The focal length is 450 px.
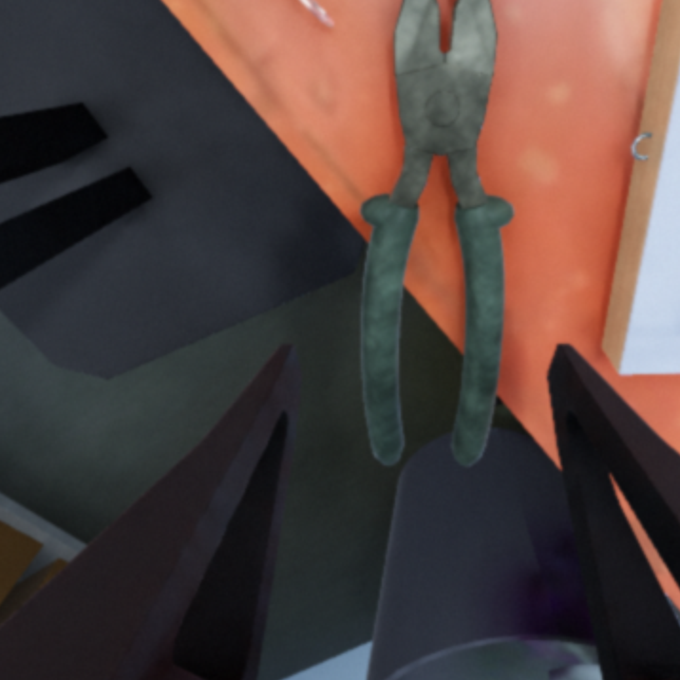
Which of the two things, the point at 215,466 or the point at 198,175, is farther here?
the point at 198,175

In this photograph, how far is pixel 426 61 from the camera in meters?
0.096

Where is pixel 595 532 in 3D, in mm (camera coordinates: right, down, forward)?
(54, 38, 96)

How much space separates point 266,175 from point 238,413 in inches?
23.16

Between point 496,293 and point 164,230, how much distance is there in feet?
2.163

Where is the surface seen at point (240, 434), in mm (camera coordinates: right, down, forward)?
(-16, 15, 89)

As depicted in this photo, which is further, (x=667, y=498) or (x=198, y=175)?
(x=198, y=175)

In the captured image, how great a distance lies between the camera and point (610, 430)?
8.1cm

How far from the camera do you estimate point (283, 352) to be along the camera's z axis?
0.111 m

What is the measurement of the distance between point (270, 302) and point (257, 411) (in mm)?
663

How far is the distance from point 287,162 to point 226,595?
1.916 feet

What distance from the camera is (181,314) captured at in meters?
0.781

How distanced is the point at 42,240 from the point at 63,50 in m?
0.269

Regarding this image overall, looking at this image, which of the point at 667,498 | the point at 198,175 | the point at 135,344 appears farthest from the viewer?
the point at 135,344

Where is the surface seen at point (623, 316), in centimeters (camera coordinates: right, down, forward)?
(8.9, -0.8, 12.9)

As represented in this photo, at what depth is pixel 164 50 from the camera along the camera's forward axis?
54.4 cm

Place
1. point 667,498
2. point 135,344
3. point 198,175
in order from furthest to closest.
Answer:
point 135,344 → point 198,175 → point 667,498

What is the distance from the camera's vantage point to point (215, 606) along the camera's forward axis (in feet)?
0.345

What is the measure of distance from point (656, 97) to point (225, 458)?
5.05 inches

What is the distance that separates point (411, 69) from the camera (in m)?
0.097

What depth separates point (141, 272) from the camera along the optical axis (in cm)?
74.4

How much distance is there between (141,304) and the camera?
0.780 metres
